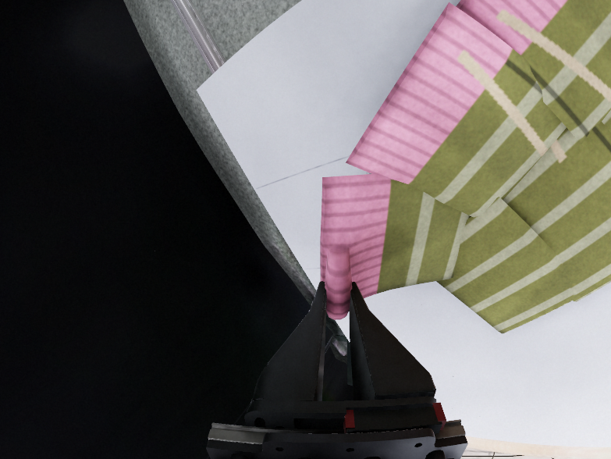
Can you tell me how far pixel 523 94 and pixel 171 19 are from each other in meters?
1.301

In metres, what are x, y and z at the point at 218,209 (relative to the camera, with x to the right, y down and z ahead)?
(-0.308, -0.070, 1.165)

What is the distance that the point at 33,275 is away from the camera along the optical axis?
700 mm

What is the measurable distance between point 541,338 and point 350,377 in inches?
51.09

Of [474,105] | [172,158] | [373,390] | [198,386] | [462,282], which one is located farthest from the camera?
[172,158]

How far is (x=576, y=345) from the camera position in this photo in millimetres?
189

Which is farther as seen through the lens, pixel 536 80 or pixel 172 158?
pixel 172 158

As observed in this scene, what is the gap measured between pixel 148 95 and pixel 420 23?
3.682 feet

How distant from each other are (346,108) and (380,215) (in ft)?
0.260

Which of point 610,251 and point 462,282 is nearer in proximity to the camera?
point 610,251

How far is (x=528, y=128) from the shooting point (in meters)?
0.125

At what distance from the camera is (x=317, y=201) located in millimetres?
262

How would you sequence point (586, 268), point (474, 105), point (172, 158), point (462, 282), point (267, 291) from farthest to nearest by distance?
1. point (267, 291)
2. point (172, 158)
3. point (462, 282)
4. point (586, 268)
5. point (474, 105)

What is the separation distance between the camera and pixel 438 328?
0.266m

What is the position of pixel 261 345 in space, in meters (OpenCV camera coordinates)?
(-0.163, 0.416, 1.164)

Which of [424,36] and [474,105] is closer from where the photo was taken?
[474,105]

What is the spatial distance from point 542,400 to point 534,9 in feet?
1.064

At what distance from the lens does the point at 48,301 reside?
28.18 inches

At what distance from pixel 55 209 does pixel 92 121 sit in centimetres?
29.3

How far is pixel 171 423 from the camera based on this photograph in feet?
2.888

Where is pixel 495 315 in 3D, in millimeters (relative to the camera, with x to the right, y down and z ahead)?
(131, 60, 204)

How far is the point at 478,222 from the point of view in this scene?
6.70 inches

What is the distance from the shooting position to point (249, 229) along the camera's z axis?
4.097ft
